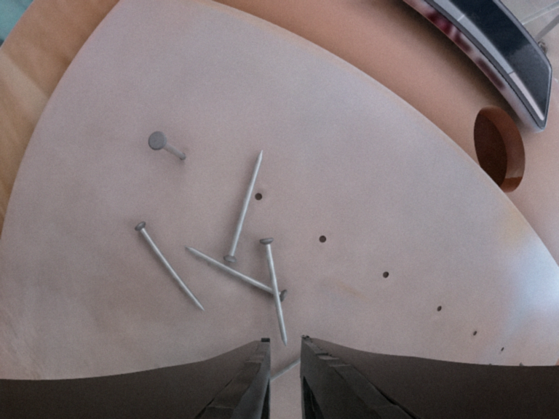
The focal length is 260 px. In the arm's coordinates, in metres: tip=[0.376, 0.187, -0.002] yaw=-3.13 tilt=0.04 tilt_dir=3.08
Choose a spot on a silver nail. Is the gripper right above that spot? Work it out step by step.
Silver nail: pixel (272, 278)
Going straight down, the gripper lands at: (283, 342)
Error right in the picture ≈ -0.004 m
Error up in the picture ≈ 0.023 m
Picture right, in the arm's axes = (cos(yaw), sin(yaw)) = (cos(-3.13), sin(-3.13)) = (-1.000, -0.012)
Picture up, in the arm's axes = (-sin(yaw), cos(yaw)) = (0.012, -1.000)
Move = error right · picture right + error up · picture up = -0.004 · (-1.000, -0.012) + 0.023 · (0.012, -1.000) = (0.004, -0.023) m
New position = tip + move = (0.376, 0.187) + (0.004, -0.023) = (0.380, 0.164) m
Distance to move = √(0.004² + (-0.023)²) = 0.023 m
Lined up (within 0.02 m)? 0.023 ≥ 0.02, so no
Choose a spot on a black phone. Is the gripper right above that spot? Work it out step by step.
Black phone: pixel (493, 49)
Going straight down, the gripper lands at: (283, 342)
Error right in the picture ≈ 0.114 m
Error up in the picture ≈ 0.131 m
Picture right, in the arm's axes = (cos(yaw), sin(yaw)) = (cos(-3.13), sin(-3.13)) = (-1.000, -0.012)
Picture up, in the arm's axes = (-sin(yaw), cos(yaw)) = (0.012, -1.000)
Move = error right · picture right + error up · picture up = 0.114 · (-1.000, -0.012) + 0.131 · (0.012, -1.000) = (-0.112, -0.132) m
New position = tip + move = (0.376, 0.187) + (-0.112, -0.132) = (0.264, 0.055) m
Distance to move = √((-0.112)² + (-0.132)²) = 0.173 m
Lined up (within 0.02 m)? 0.173 ≥ 0.02, so no
